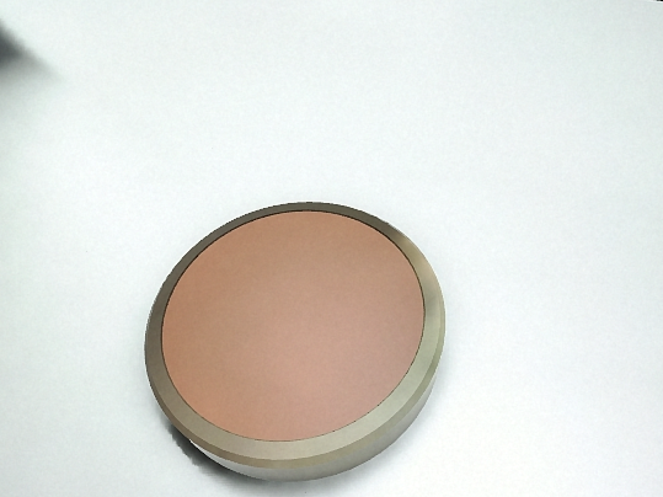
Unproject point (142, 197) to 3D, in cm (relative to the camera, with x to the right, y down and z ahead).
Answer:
(-5.4, -1.5, 12.0)

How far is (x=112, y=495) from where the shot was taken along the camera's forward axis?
0.071 meters

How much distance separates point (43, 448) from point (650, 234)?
0.127 meters

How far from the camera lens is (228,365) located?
0.075m

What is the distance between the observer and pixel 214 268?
8.9 centimetres

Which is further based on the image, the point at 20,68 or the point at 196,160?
the point at 20,68

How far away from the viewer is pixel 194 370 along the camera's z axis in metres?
0.075

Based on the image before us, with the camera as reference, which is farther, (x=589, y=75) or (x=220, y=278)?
(x=589, y=75)

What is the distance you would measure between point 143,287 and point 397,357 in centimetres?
6.2

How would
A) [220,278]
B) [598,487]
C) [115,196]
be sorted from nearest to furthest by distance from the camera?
[598,487], [220,278], [115,196]

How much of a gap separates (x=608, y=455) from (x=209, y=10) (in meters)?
0.225

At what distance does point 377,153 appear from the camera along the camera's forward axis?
4.82 inches

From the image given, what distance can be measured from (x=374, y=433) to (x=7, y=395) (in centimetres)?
7.5

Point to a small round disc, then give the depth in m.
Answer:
[356, 337], 0.076 m

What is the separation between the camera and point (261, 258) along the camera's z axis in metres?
0.090

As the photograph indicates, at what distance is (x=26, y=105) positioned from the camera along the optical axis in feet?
0.541

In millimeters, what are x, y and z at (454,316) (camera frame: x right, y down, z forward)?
(24, 13, 87)

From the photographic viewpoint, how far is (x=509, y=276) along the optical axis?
9.2 centimetres
